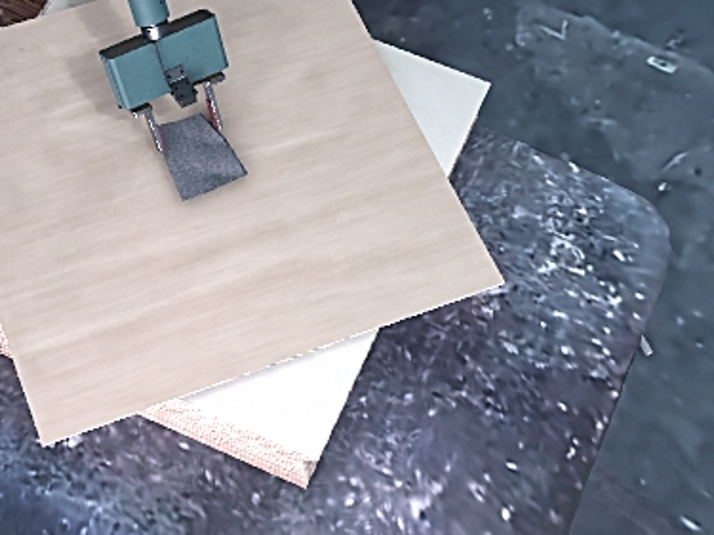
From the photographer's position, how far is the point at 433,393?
72.77 inches

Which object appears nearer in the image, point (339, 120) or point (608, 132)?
point (339, 120)

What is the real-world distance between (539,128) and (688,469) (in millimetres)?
801

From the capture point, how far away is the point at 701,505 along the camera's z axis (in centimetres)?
272.6

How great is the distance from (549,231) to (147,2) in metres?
0.63

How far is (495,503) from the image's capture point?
5.859 feet

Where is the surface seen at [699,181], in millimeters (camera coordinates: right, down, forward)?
(730, -183, 3071)

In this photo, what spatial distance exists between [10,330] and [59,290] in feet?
0.26

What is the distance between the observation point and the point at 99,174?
1866mm

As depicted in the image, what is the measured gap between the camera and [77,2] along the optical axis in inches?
78.85

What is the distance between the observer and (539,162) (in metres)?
2.03

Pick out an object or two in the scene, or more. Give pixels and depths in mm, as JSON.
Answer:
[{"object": "plywood sheet", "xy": [292, 395], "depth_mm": 1745}, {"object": "pale top panel", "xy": [92, 256], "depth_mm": 1806}]

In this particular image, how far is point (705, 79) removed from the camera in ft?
10.51

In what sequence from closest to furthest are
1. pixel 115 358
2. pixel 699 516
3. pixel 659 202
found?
pixel 115 358 < pixel 699 516 < pixel 659 202

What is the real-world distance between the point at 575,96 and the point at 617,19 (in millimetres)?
245

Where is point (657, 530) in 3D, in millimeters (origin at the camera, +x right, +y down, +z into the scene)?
(558, 488, 2695)

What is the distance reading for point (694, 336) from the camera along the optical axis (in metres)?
2.89

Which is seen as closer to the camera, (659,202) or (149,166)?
(149,166)
